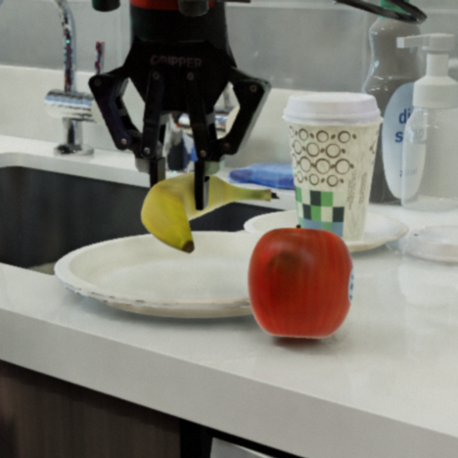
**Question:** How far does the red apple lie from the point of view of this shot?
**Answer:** About 0.748m.

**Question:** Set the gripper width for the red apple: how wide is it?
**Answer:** About 0.070m.

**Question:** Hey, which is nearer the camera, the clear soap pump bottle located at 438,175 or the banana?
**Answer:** The banana.

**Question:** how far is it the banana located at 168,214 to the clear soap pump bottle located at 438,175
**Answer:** About 0.457m.

